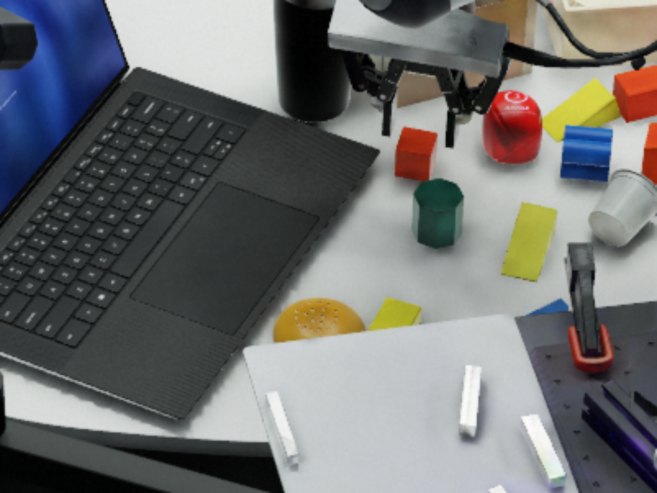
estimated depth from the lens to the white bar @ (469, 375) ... 2.52 metres
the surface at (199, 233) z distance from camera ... 2.85 metres
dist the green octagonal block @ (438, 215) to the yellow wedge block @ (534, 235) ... 0.08 metres
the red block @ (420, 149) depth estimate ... 2.90 metres
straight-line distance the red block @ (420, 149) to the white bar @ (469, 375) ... 0.42 metres
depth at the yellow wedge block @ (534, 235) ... 2.85 metres
